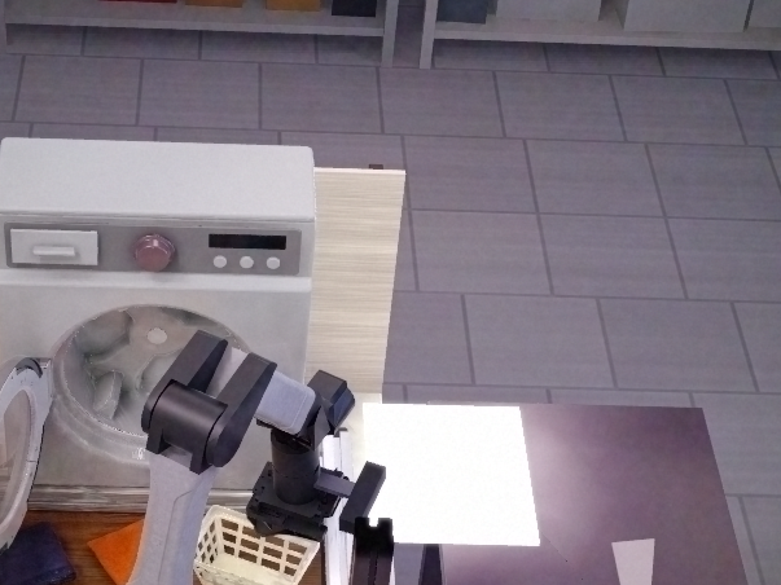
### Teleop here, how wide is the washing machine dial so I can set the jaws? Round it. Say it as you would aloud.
five centimetres

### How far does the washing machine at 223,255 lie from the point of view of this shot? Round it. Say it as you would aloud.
two hundred twenty-two centimetres

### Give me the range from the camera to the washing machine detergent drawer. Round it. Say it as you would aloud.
two hundred nineteen centimetres

